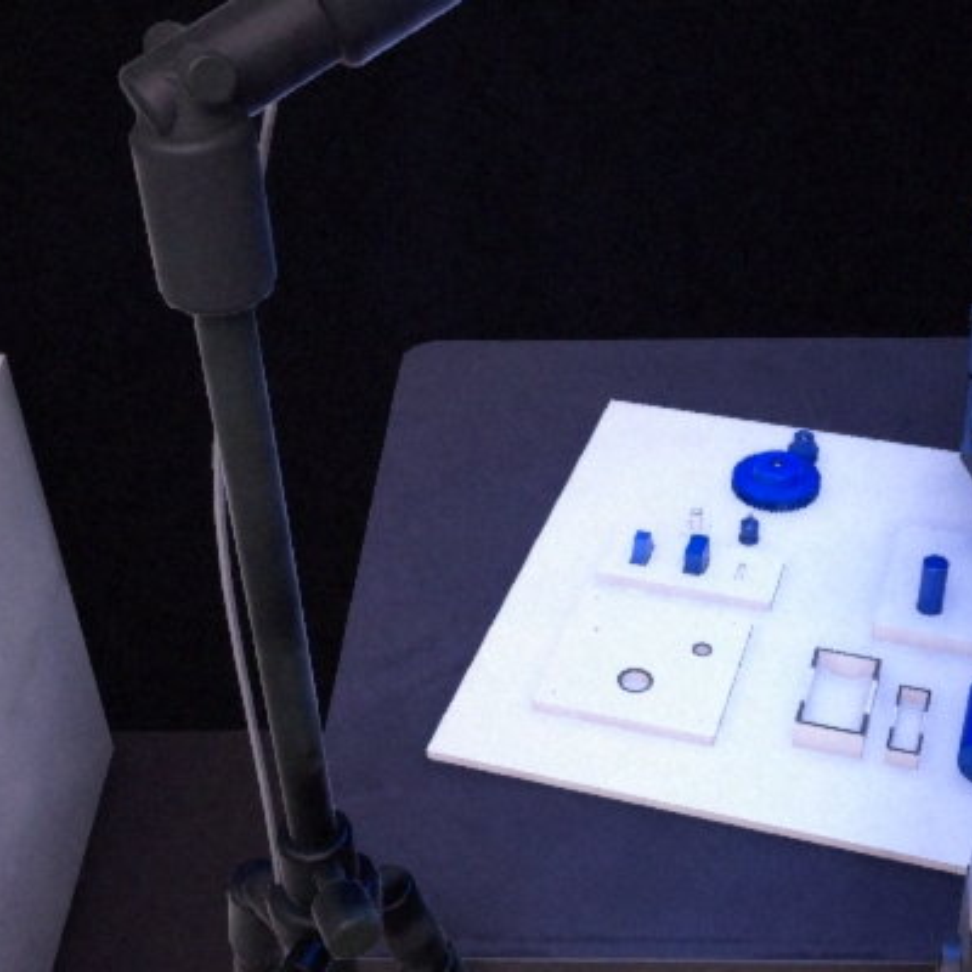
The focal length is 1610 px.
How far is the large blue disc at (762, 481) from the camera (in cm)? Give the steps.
Actual span ≈ 6.1 cm
Edge pixels: (732, 481), (820, 481)
Span in pixels = 820 − 732 = 88 px
Distance = focal length × actual span / span in pixels = 1610 × 6.1 / 88 = 111.6 cm
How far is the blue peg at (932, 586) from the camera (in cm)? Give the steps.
Actual span ≈ 4.0 cm
Edge pixels: (928, 615), (937, 554)
Span in pixels = √((937 − 928)² + (615 − 554)²) = 62 px
Distance = focal length × actual span / span in pixels = 1610 × 4.0 / 62 = 103.9 cm
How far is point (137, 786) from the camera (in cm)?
194.0
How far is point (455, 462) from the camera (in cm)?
118.1
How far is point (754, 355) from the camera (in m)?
1.290
